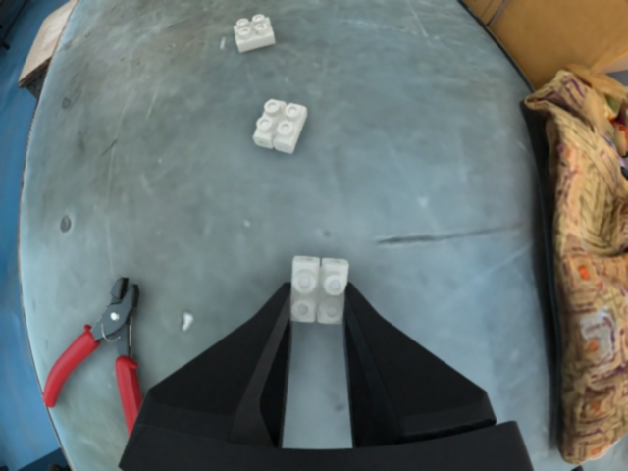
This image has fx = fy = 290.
<question>Along the gripper's pointing direction, would the white connector at x=272, y=130 lie beyond a 30 mm advance? Yes or no?</question>
<answer>yes</answer>
<question>Sideways move to line up with the white connector at x=272, y=130, please.</question>
<answer>left 23 mm</answer>
<question>Give the vertical distance between the gripper's pointing direction and the white connector at x=272, y=130 in the hand-mounted camera view.</question>
<answer>up 55 mm</answer>
